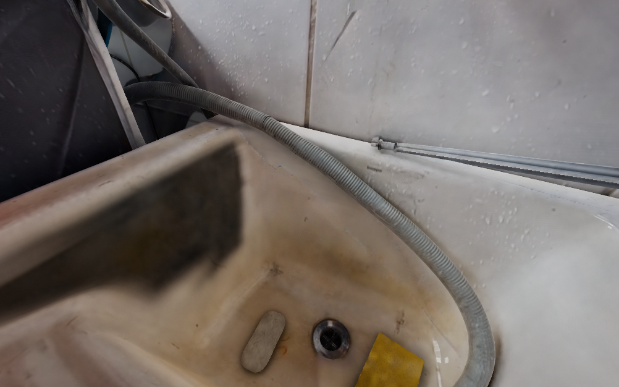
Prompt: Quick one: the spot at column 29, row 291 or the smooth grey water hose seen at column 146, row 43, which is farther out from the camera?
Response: smooth grey water hose seen at column 146, row 43

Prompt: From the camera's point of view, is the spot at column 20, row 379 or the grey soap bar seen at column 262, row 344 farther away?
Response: grey soap bar seen at column 262, row 344

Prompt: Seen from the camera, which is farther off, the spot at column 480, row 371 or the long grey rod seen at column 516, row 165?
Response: spot at column 480, row 371

